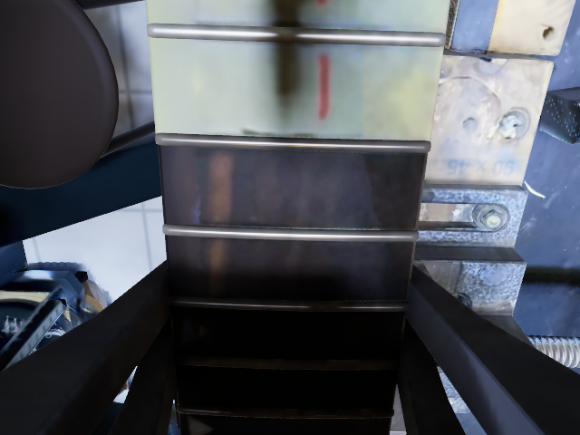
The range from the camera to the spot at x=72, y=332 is seven centimetres.
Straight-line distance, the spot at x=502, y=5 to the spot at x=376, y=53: fourteen centimetres.
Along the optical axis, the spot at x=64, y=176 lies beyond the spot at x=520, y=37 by forty-seven centimetres.
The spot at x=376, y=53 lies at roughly eight centimetres from the camera.
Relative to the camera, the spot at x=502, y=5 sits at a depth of eighteen centimetres.
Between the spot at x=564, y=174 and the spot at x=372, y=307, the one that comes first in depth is the spot at x=372, y=307.
